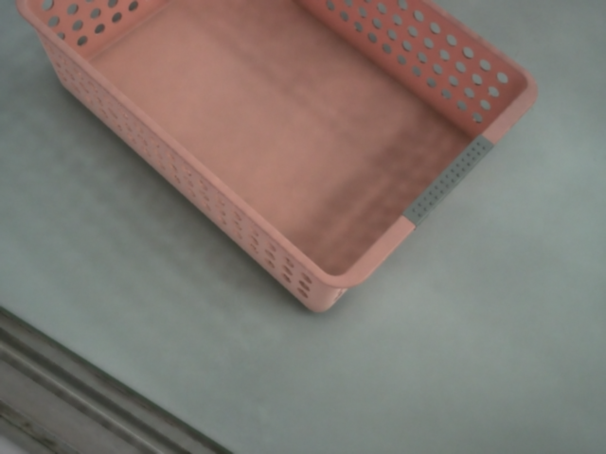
**Question:** how far apart the pink plastic basket @ (235, 142) and the point at (237, 56)
Use a full sentence.
**Answer:** In the real scene, the pink plastic basket @ (235, 142) and the point at (237, 56) are separated by 0.080 metres, point to point.

**Question:** Tell me how far into the scene the point at (151, 114) sits, measured from the camera. Use a full sentence.
**Answer:** From where the picture was taken, the point at (151, 114) is about 0.513 metres away.

**Question:** Is the camera more than 0.19 metres away from the point at (500, 445)? Write 1 for yes and 0 for no.
**Answer:** 1

**Question:** Find the depth of the pink plastic basket @ (235, 142). Use a full sentence.
**Answer:** The estimated depth of the pink plastic basket @ (235, 142) from the camera is 0.509 metres.

**Question:** depth from camera for the point at (130, 102)
Use a full sentence.
**Answer:** From where the picture was taken, the point at (130, 102) is about 0.418 metres away.

